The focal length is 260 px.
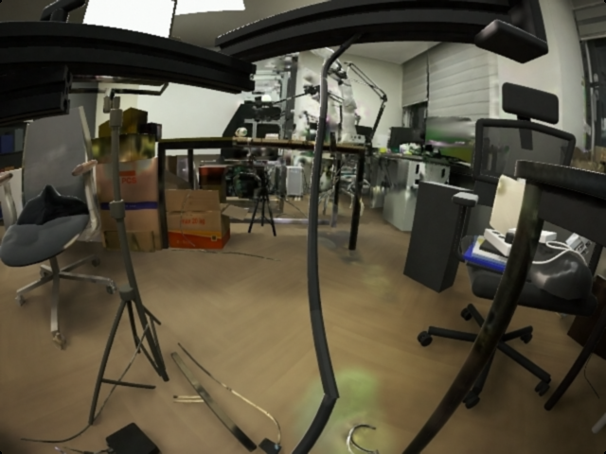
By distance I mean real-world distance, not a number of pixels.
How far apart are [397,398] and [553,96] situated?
52.04 inches

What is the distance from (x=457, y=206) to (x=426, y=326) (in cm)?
63.9

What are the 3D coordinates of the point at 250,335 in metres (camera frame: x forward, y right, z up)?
(0.971, -0.212, -0.437)

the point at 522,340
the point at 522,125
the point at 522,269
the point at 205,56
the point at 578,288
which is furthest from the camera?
the point at 522,340

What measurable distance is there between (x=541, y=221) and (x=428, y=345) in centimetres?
87.9

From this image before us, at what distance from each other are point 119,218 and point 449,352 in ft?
3.99

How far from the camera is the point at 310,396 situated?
2.278 feet

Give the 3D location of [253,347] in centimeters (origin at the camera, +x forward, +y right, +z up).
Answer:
(90.2, -18.9, -45.9)

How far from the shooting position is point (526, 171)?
0.23 m

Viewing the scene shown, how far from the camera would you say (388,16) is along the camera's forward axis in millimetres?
125

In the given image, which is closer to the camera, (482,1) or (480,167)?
(482,1)

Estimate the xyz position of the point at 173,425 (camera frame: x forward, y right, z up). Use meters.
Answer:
(0.519, -0.366, -0.561)

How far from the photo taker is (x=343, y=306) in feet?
3.98

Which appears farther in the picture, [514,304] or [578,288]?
[578,288]

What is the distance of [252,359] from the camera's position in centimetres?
83.8

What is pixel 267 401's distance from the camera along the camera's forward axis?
2.181 feet

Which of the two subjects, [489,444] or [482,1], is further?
[489,444]

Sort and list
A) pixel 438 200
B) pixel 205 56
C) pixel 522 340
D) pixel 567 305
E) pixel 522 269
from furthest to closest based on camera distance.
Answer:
pixel 438 200
pixel 522 340
pixel 567 305
pixel 522 269
pixel 205 56

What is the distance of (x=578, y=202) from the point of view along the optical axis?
16.5cm

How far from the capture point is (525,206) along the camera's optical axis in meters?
0.25

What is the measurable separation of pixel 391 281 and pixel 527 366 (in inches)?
37.41

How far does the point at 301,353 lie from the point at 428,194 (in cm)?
108.7

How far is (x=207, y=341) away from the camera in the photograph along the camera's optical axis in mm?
899
